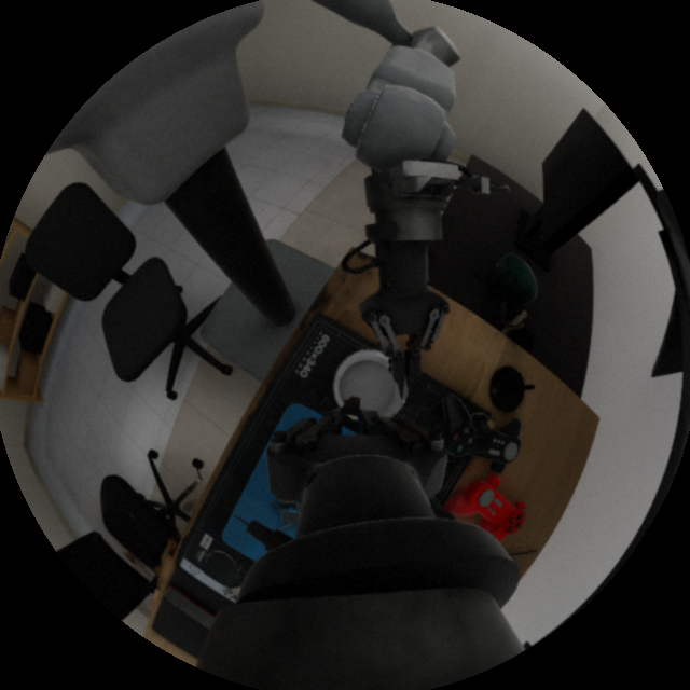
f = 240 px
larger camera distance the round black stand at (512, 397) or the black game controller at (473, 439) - The round black stand
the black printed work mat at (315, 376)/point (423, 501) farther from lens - The black printed work mat at (315, 376)
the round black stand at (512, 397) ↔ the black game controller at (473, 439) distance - 12.4 centimetres
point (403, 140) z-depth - 13.8 centimetres
